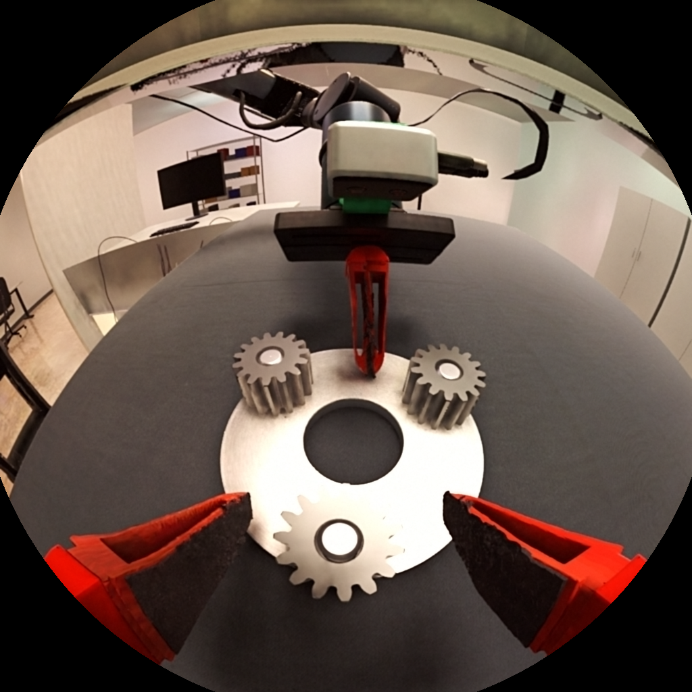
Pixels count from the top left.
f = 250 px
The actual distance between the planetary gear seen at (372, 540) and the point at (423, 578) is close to 4.5 centimeters.
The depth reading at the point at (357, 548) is 6.2 centimeters.
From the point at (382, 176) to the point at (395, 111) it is 17.7 centimeters.
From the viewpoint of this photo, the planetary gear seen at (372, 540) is 6.3 centimeters away.
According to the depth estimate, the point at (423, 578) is 7.2 centimeters from the camera.
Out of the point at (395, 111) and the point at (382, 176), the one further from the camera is the point at (395, 111).
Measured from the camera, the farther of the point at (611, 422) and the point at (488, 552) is the point at (611, 422).
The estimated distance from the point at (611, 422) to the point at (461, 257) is 31.9 centimeters.
